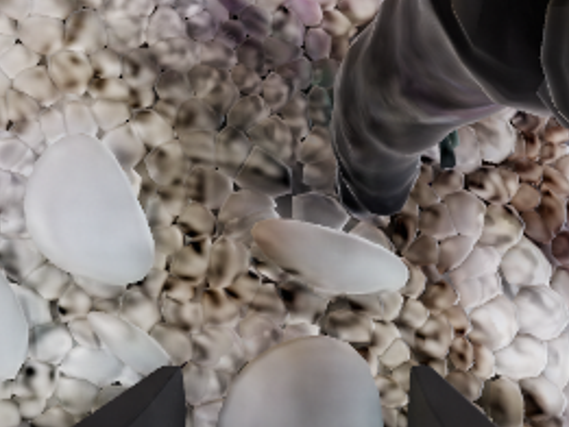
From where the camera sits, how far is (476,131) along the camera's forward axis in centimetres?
12.4

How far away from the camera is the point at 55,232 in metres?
0.105

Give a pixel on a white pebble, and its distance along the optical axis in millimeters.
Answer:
(317, 388), 99 millimeters

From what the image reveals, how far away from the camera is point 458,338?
111 mm

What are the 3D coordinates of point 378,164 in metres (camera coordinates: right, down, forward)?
(0.014, -0.007, 0.097)

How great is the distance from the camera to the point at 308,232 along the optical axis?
10.7cm

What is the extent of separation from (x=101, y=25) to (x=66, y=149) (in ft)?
0.096

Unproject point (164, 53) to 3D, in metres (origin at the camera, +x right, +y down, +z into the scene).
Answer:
(-0.022, -0.029, 0.124)

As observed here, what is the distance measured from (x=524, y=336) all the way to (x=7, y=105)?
9.8 centimetres

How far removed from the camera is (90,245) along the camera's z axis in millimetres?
104

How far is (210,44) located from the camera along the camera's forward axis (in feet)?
0.415

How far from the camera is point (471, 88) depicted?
0.220ft

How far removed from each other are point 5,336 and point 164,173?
0.036 metres

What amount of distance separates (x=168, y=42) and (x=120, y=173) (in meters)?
0.028

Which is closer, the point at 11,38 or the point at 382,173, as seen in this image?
the point at 382,173

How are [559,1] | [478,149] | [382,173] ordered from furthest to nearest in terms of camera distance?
[478,149] → [382,173] → [559,1]

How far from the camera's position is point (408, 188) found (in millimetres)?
111

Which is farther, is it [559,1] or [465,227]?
[465,227]
